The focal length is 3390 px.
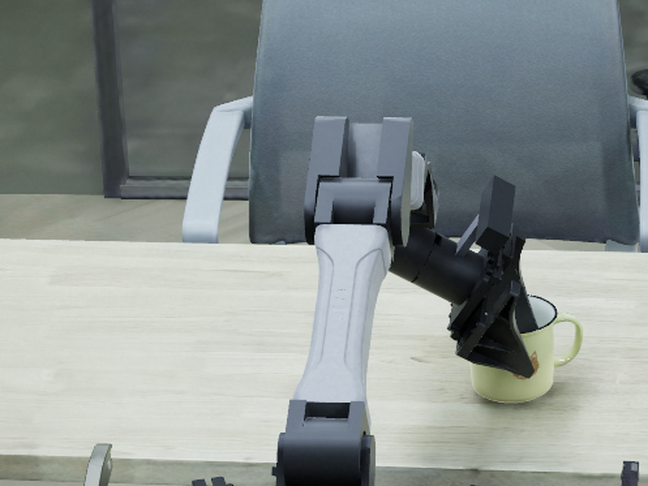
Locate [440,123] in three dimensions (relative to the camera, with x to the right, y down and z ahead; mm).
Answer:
(147, -152, 4289)

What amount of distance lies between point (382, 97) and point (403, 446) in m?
0.940

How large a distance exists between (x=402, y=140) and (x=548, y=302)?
457mm

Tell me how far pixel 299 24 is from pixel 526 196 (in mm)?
363

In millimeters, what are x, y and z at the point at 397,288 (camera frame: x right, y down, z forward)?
(81, 51, 3762)

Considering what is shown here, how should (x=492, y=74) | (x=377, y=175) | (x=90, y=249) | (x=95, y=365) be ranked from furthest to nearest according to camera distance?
(x=492, y=74)
(x=90, y=249)
(x=95, y=365)
(x=377, y=175)

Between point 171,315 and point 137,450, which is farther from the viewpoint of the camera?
point 171,315

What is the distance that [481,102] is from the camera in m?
4.274

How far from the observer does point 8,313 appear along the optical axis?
375.2 centimetres

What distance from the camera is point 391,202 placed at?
308.1 centimetres

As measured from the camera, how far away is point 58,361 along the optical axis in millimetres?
3639

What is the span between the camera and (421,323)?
144.85 inches

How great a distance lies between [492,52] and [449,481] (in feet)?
3.278

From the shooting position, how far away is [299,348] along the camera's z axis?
3639 mm

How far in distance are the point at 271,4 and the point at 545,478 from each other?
1.082m

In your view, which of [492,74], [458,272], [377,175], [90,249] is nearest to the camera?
[377,175]

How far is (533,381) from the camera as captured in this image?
3.487 metres

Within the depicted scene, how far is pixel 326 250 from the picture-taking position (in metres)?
3.059

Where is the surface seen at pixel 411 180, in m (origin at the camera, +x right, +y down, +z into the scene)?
(0.081, -0.058, 3.144)

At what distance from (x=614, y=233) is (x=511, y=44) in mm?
279

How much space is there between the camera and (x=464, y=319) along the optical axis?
3.407 meters

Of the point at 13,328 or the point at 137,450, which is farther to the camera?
the point at 13,328

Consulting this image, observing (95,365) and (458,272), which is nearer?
(458,272)
